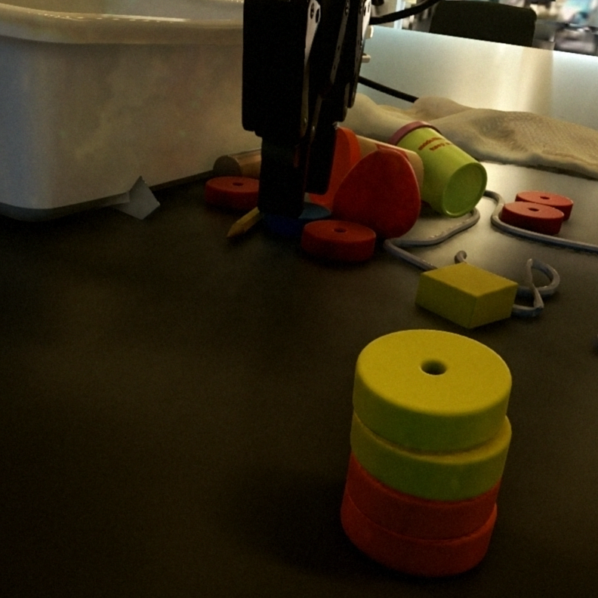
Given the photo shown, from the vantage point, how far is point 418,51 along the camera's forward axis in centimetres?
196.1

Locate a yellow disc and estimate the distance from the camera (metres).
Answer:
(444, 398), 0.163 metres

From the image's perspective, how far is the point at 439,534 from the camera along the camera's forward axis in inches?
6.62

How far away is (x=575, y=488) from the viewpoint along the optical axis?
8.47 inches

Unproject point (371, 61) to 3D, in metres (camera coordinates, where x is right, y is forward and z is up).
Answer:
(0.142, 1.494, 0.464)

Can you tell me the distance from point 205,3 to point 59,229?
1.153 ft

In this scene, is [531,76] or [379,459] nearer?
[379,459]

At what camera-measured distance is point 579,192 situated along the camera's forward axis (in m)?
0.58

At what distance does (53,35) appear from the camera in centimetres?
30.7

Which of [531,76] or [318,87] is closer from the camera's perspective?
[318,87]

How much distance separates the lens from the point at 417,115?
739 mm

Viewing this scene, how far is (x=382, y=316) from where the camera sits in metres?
0.31

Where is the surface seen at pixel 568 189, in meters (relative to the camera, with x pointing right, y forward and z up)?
(0.205, 0.584, 0.083)

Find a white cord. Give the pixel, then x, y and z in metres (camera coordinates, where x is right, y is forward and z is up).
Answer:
(499, 225), at (0.117, 0.449, 0.043)

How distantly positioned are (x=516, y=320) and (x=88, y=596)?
8.64 inches

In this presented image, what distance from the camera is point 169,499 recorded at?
0.19 m

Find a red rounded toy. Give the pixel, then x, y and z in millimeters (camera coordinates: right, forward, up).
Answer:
[359,197], at (30, 386, 51)

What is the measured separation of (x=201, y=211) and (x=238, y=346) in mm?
164

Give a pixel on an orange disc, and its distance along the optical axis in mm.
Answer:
[361,485], 174 mm

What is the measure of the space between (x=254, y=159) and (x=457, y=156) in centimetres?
12.0

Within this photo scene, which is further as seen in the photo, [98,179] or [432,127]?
[432,127]

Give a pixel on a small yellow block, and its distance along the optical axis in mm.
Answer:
[464,305], 307 mm
